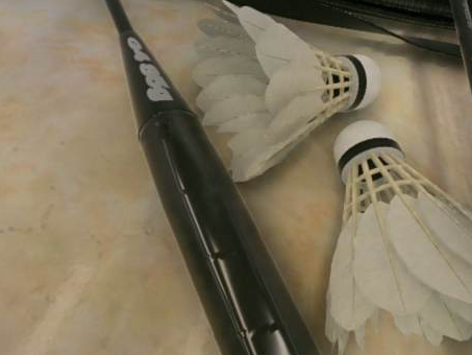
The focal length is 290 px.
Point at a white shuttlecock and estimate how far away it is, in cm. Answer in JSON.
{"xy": [401, 276], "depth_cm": 7.0}
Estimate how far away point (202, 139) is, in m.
0.100
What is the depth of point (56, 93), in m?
0.141
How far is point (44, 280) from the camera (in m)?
0.103
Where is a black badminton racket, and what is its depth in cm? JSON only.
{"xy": [223, 270], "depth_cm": 8.1}
